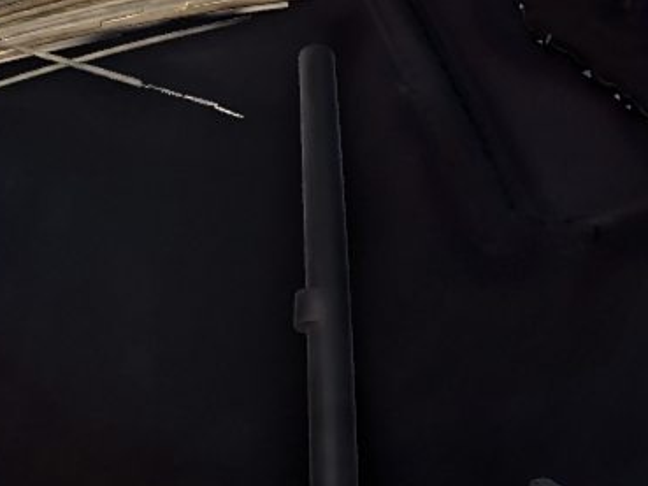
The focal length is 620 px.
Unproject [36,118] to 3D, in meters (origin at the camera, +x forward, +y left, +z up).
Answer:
(0.211, 0.107, 0.047)

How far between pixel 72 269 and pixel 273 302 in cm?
6.5

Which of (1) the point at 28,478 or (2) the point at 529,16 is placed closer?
(1) the point at 28,478

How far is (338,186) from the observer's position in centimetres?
18.4

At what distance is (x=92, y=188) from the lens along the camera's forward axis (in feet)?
0.646

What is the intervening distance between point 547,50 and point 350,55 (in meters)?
0.079

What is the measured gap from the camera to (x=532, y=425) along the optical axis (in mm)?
164

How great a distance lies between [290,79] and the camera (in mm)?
217

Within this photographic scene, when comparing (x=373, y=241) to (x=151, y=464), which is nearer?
(x=151, y=464)

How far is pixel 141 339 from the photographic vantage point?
6.88 inches

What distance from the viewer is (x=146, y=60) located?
0.727 ft

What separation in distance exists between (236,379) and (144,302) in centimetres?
3.7

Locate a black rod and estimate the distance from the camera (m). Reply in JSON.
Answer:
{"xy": [316, 74], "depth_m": 0.201}

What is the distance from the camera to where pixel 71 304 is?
179mm

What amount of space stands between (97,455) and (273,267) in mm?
76

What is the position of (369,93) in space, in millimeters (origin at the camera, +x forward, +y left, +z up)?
(214, -16, 53)

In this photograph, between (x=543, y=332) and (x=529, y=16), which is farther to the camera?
(x=529, y=16)

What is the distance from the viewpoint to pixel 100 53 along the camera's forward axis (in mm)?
220
